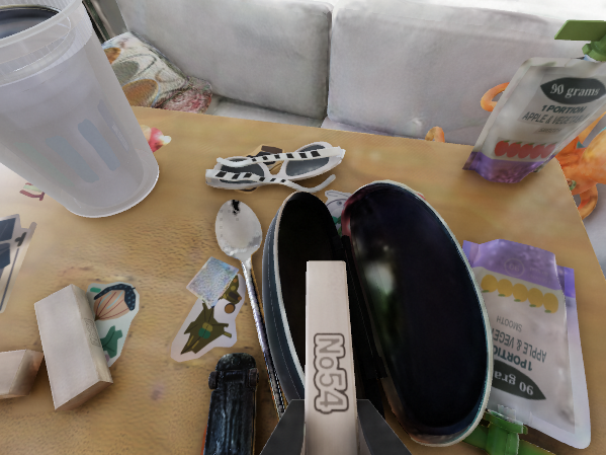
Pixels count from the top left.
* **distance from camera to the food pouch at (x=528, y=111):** 21 centimeters
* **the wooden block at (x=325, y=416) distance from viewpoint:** 8 centimeters
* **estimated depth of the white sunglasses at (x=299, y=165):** 27 centimeters
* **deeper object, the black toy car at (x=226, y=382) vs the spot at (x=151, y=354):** the spot at (x=151, y=354)
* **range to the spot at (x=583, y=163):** 67 centimeters
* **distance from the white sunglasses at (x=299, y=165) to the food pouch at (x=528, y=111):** 18 centimeters
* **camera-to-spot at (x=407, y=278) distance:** 20 centimeters
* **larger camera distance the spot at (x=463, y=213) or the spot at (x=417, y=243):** the spot at (x=463, y=213)
